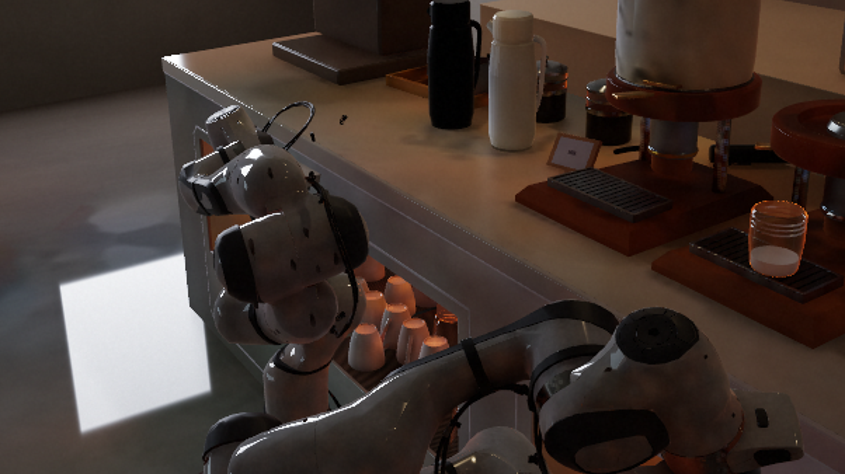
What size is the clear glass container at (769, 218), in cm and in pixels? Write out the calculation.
Actual span ≈ 10.0 cm
Opposite edges: (771, 276), (781, 200)
Span in pixels = √((781 - 771)² + (276 - 200)²) = 77 px
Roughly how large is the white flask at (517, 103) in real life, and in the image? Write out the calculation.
Actual span ≈ 23.9 cm
Opposite edges: (516, 28), (518, 151)
Span in pixels = √((518 - 516)² + (151 - 28)²) = 123 px
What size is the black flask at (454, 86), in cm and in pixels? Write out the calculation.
Actual span ≈ 24.0 cm
Opposite edges: (453, 12), (455, 129)
Span in pixels = √((455 - 453)² + (129 - 12)²) = 117 px
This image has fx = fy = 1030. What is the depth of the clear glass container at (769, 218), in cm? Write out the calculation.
Depth = focal length × actual span / span in pixels = 1030 × 10.0 / 77 = 133.8 cm
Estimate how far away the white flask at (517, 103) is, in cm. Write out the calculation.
Depth = focal length × actual span / span in pixels = 1030 × 23.9 / 123 = 200.1 cm
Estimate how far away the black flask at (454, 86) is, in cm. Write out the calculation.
Depth = focal length × actual span / span in pixels = 1030 × 24.0 / 117 = 211.3 cm
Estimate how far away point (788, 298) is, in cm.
131.4
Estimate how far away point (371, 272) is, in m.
2.575
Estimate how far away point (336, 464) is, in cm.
98.4
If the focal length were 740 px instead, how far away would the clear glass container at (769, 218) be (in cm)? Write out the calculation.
Depth = focal length × actual span / span in pixels = 740 × 10.0 / 77 = 96.1 cm
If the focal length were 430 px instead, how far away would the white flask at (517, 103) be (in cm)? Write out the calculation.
Depth = focal length × actual span / span in pixels = 430 × 23.9 / 123 = 83.6 cm
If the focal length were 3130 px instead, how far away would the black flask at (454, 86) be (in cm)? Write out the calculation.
Depth = focal length × actual span / span in pixels = 3130 × 24.0 / 117 = 642.1 cm
